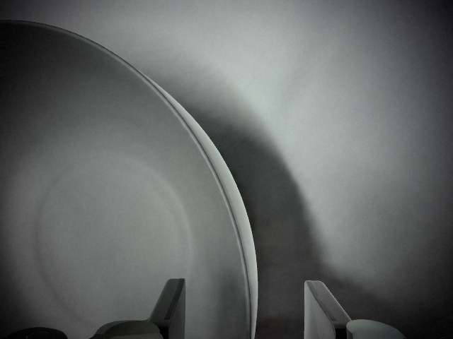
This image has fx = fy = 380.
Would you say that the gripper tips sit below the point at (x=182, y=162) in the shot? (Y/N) Y
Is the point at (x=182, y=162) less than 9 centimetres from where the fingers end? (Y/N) Y
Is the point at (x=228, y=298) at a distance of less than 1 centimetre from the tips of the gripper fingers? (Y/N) N
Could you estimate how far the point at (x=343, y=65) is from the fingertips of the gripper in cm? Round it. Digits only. 10
